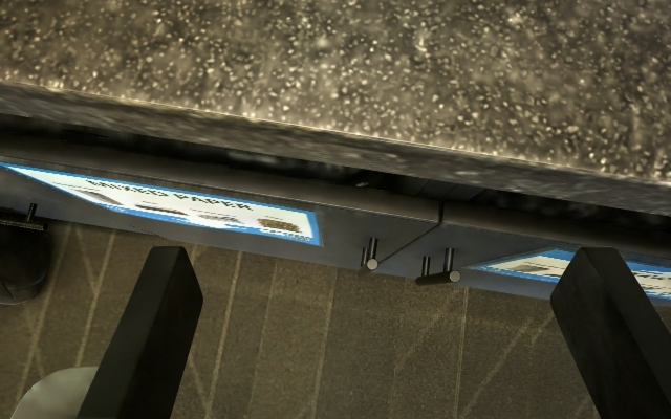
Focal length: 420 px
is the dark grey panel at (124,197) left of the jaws yes
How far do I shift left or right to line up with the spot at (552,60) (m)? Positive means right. 0.069
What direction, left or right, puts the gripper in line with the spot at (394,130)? right
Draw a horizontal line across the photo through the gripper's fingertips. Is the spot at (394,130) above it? yes
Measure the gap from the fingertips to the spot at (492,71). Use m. 0.086
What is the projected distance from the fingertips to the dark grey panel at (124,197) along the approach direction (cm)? 24.7
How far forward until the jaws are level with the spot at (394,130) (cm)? 5.2
